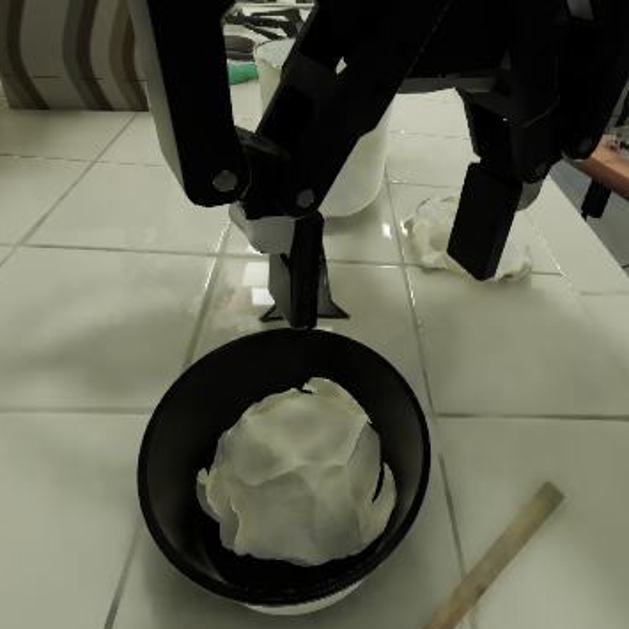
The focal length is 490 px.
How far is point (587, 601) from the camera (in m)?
0.166
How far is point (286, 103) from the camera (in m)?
0.124
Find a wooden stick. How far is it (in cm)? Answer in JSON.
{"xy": [473, 590], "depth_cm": 16.3}
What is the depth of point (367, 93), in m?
0.104
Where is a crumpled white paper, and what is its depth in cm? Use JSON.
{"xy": [305, 491], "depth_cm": 14.8}
